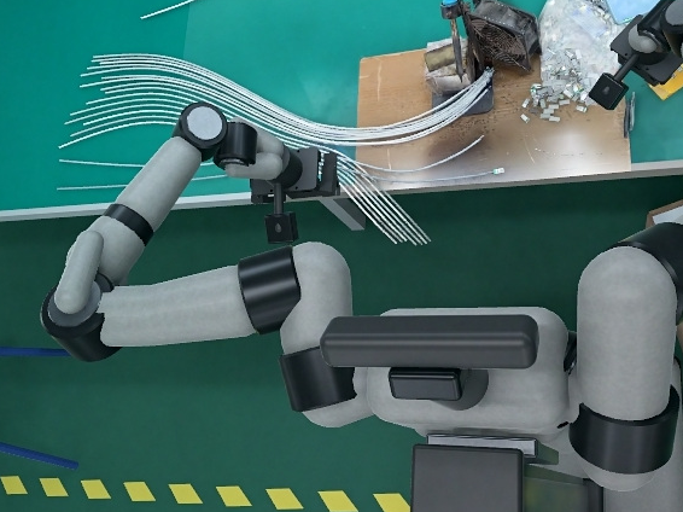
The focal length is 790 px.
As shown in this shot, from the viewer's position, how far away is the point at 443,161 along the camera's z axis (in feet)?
4.503

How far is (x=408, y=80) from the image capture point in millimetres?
1446

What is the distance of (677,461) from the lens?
64.53 inches

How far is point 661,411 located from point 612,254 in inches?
6.22

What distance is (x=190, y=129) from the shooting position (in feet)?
3.253

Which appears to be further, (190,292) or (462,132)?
(462,132)

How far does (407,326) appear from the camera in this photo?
2.121ft

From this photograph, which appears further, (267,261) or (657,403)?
(267,261)

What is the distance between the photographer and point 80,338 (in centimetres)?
85.4

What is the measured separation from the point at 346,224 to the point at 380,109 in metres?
0.778

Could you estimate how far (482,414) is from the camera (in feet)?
2.452

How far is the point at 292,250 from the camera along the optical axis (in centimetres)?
85.0

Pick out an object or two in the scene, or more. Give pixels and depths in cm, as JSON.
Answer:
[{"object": "black metal stand", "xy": [448, 13], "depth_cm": 121.7}, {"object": "brown cardboard sheet", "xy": [485, 156], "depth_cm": 135.3}, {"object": "black cooling fan", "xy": [511, 44], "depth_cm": 131.4}]

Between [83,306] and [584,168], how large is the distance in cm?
82.4

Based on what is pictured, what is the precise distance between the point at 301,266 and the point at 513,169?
2.034ft

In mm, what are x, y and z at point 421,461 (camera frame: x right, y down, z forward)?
(80, 205, 786)

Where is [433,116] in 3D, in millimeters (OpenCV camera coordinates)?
(163, -247, 1398)

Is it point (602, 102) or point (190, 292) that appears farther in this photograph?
point (602, 102)
